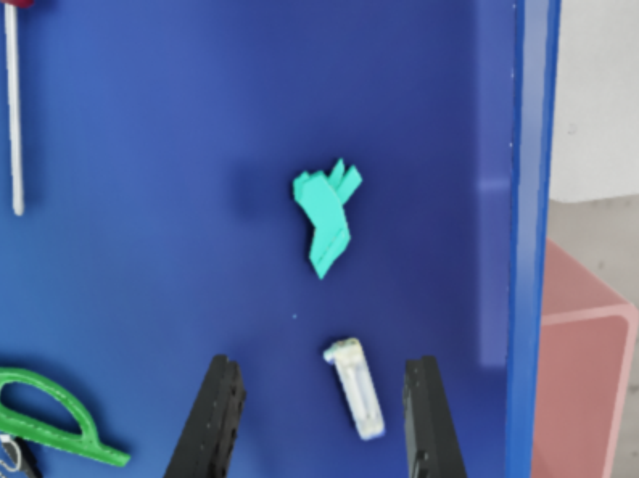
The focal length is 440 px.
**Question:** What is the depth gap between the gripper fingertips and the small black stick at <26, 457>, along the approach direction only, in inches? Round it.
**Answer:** About 2 inches, forward only.

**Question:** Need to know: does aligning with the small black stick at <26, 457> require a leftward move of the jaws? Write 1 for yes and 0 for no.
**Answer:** 1

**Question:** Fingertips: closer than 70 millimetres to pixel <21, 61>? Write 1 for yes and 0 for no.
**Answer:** 0

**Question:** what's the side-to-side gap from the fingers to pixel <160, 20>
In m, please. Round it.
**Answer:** Estimate: 0.06 metres left.

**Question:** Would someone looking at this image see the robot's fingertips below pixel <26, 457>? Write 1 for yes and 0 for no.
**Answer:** 0.

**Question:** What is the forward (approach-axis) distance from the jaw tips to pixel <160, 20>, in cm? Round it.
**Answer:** Roughly 11 centimetres.

